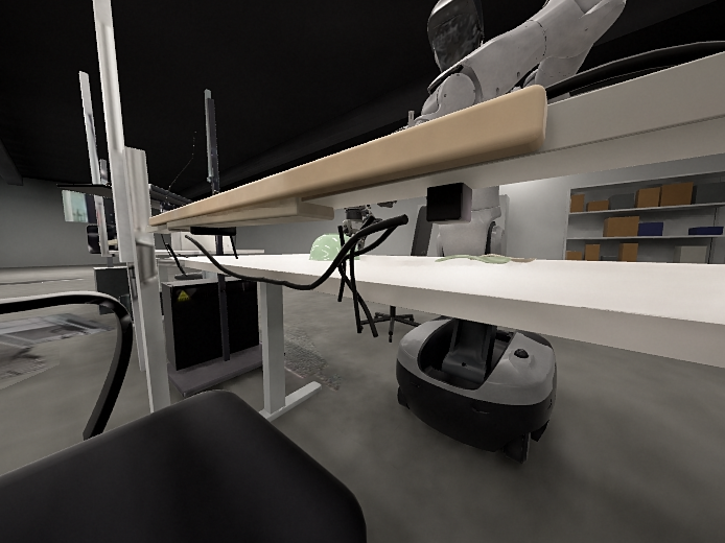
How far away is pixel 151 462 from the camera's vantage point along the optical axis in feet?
1.076

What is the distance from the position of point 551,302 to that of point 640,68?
0.399 ft

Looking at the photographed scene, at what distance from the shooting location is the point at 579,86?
93mm

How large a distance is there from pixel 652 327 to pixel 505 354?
96.7 centimetres

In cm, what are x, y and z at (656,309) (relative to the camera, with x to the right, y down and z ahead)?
(16.4, 2.2, 14.2)

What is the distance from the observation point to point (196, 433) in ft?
1.251

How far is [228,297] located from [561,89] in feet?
5.386

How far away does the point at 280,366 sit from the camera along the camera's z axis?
1.075m

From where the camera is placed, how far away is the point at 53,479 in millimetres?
297

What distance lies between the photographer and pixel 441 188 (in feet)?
0.458

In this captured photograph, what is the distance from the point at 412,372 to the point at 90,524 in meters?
0.928

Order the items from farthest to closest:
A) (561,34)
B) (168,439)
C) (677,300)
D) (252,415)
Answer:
(561,34)
(252,415)
(168,439)
(677,300)

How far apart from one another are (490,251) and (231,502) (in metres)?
0.973

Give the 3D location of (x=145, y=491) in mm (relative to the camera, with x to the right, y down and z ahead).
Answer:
(-275, 278, 288)

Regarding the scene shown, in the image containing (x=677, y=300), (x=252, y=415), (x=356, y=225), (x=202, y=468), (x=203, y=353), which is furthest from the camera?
(x=203, y=353)

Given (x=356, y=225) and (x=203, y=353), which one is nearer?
(x=356, y=225)

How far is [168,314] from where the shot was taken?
127.7cm

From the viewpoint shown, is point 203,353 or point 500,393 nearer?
point 500,393

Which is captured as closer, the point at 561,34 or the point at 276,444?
the point at 276,444

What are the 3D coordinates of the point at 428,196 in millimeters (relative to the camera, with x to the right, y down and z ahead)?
(38, -44, 144)

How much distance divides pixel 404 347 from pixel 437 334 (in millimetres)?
206

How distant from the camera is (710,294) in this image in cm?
18.7

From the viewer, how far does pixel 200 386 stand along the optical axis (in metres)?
1.167
